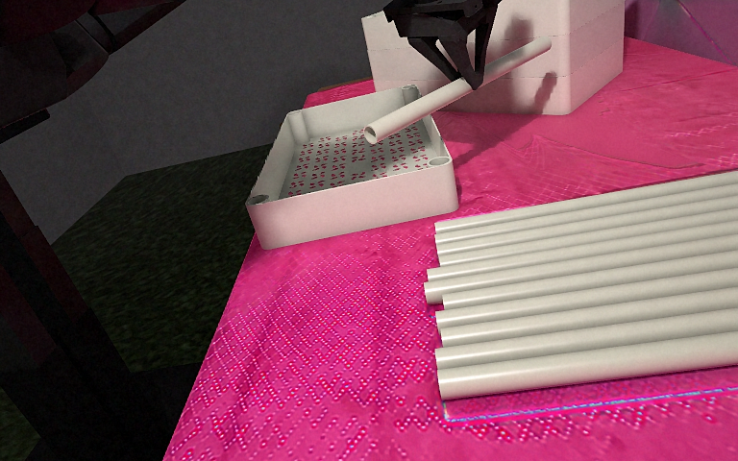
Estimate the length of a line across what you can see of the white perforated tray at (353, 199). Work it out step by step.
True span ≈ 22.6 cm
Opposite edges: (253, 184), (445, 145)
Span in the image = √((445 − 253)² + (184 − 145)²) = 196 px
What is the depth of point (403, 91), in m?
0.780
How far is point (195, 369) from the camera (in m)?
1.199
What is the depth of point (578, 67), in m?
0.662
